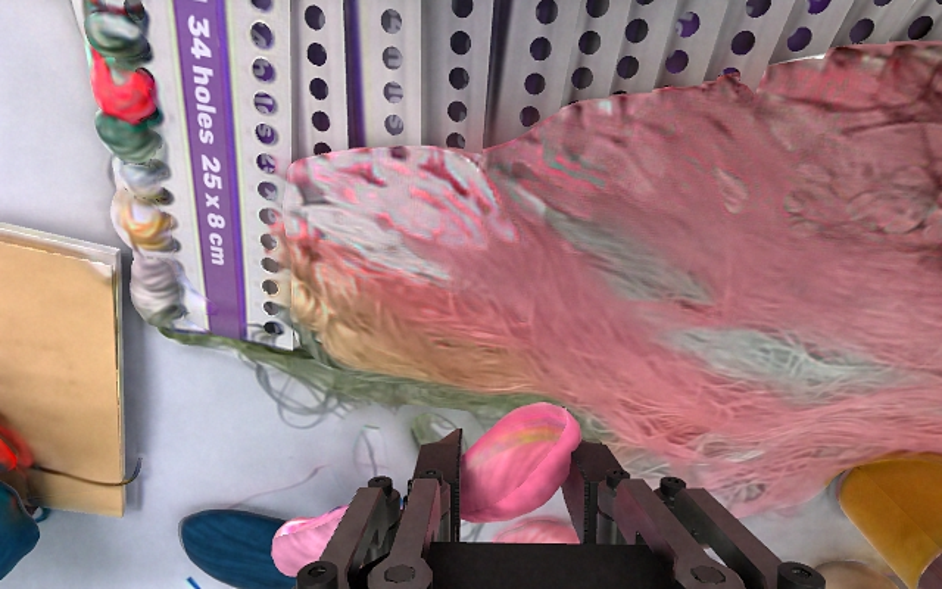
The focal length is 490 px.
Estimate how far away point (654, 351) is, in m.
0.276
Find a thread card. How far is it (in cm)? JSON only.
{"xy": [434, 81], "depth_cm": 21.7}
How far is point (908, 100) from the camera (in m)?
0.213
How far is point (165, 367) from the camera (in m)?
0.306
